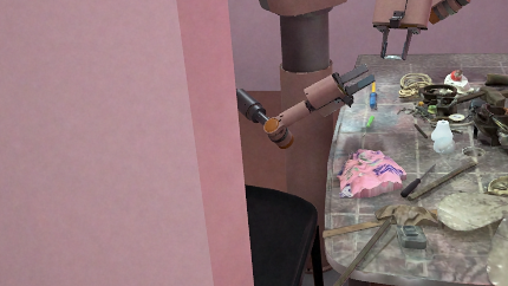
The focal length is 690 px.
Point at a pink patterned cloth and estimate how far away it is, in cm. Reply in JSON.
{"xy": [362, 168], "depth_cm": 176.9}
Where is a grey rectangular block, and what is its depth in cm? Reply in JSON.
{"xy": [405, 238], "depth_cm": 150.1}
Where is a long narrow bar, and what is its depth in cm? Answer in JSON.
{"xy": [428, 189], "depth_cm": 167.7}
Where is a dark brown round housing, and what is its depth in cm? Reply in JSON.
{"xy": [432, 96], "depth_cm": 205.9}
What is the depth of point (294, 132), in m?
2.370
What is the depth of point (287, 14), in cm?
210.3
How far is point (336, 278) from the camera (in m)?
2.613
